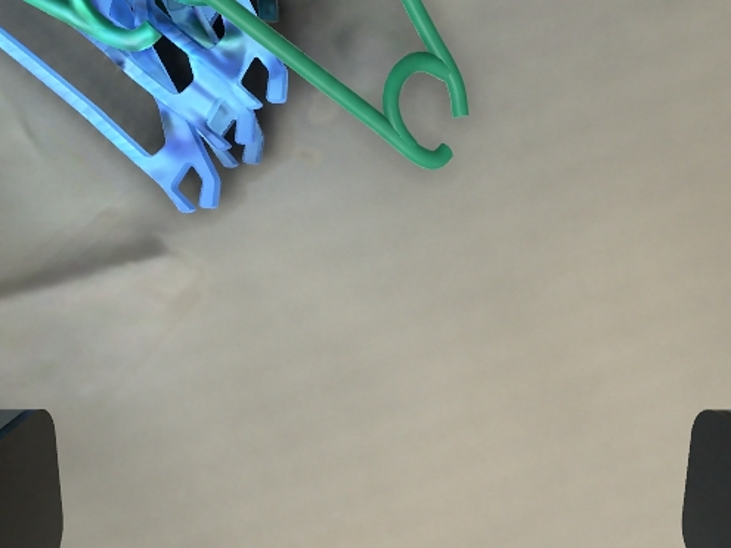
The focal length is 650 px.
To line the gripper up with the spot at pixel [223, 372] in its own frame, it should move 6.1 cm left and 5.9 cm down.
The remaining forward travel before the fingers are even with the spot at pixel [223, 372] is 21.9 cm.
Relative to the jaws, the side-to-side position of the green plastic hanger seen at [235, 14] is 4.2 cm left.
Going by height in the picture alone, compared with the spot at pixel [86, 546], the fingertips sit higher.
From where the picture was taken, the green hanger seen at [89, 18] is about 25.3 cm away.
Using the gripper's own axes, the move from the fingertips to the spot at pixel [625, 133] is 12.9 cm right, 5.6 cm up and 22.6 cm forward.
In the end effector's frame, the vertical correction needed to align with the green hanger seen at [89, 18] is 9.7 cm up.
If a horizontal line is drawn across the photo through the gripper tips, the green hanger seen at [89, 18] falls above it.
